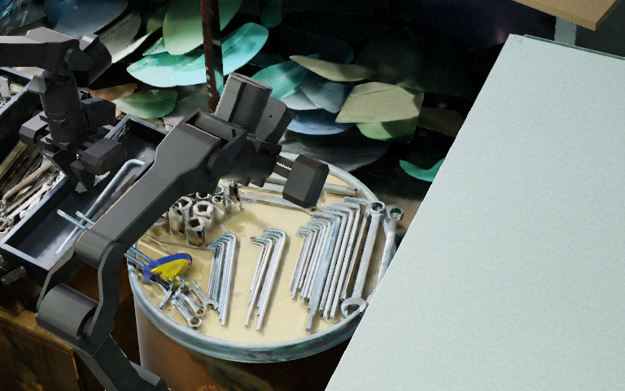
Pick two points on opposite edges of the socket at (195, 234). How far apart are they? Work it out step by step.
Actual size ≈ 4.5 cm
Opposite edges: (195, 216), (195, 246)
Size in the image = 246 − 216 = 30 px
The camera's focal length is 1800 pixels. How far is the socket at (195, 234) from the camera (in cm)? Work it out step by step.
Depth = focal length × actual size ÷ size in the image = 1800 × 4.5 ÷ 30 = 270.0 cm
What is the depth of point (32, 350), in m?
2.859
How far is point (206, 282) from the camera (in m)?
2.638
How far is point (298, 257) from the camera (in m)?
2.665
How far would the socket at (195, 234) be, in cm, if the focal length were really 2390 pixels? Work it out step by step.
Depth = focal length × actual size ÷ size in the image = 2390 × 4.5 ÷ 30 = 358.5 cm
